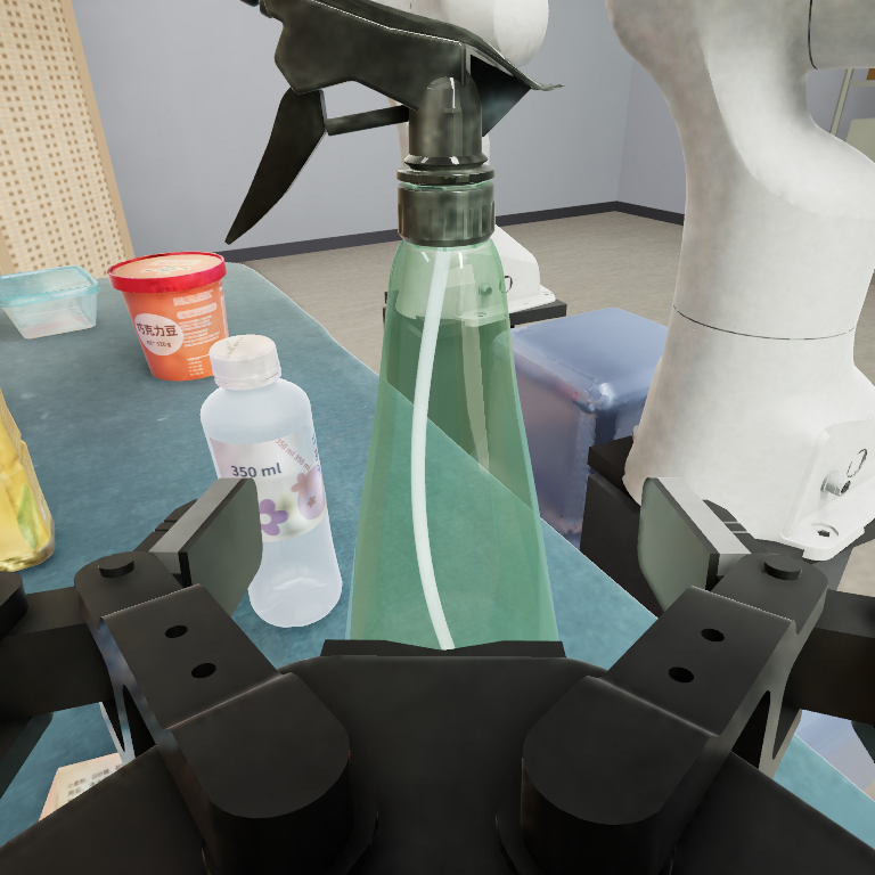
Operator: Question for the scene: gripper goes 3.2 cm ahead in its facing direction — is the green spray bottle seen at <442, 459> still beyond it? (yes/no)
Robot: Yes
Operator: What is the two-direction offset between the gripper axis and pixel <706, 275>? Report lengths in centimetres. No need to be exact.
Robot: 15 cm right and 4 cm up
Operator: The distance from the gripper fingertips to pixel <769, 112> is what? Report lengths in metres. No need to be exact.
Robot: 0.32 m
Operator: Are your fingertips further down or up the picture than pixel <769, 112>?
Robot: Down
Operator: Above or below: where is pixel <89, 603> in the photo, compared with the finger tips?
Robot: Below
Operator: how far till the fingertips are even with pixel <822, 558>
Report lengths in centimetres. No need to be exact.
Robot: 24 cm
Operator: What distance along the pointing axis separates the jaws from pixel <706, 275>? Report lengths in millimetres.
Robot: 265 mm
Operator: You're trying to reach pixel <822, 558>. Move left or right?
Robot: Right
